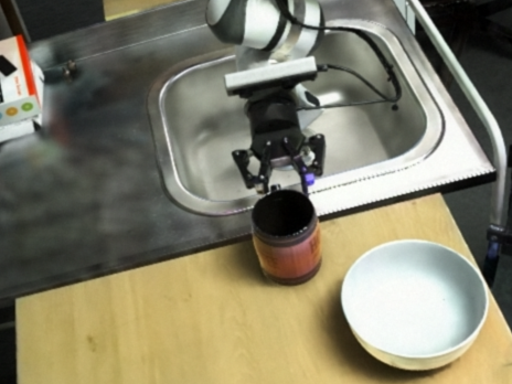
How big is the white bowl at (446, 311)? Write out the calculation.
Actual size ≈ 17.8 cm
Edges: (348, 271), (477, 335)
Apparent size = √((477 - 348)² + (335 - 271)²) = 144 px
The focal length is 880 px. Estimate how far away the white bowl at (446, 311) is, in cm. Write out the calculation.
Depth = focal length · actual size / apparent size = 880 · 17.8 / 144 = 108.8 cm
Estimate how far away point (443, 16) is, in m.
2.772
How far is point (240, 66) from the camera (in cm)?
140.7
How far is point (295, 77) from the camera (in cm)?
127.8
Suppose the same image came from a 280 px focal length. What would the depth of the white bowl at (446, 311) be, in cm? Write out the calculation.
Depth = focal length · actual size / apparent size = 280 · 17.8 / 144 = 34.6 cm
